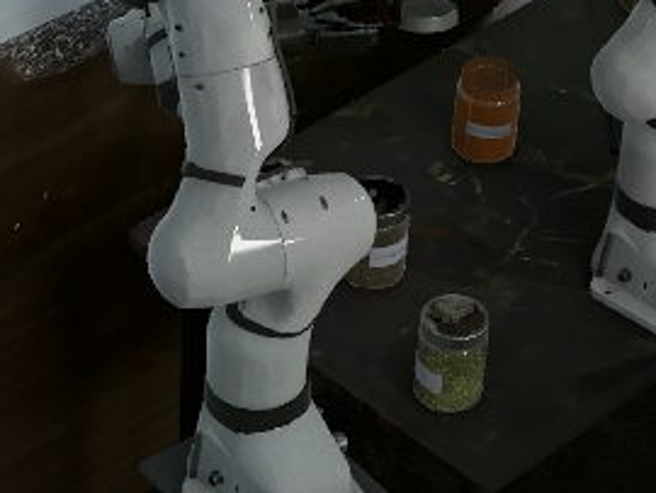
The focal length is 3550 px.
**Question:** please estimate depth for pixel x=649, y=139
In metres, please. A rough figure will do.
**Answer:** Approx. 4.1m

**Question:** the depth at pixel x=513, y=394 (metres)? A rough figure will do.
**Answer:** Approx. 4.1m

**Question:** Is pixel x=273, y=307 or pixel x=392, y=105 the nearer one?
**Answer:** Pixel x=273, y=307

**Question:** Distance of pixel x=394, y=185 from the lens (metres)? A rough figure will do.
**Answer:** Approx. 4.2m

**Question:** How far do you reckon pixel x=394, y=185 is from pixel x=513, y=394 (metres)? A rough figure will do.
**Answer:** Approx. 0.3m

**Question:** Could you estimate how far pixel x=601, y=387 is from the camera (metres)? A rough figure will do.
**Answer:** Approx. 4.1m

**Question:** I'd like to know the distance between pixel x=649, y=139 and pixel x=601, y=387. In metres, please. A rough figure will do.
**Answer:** Approx. 0.3m

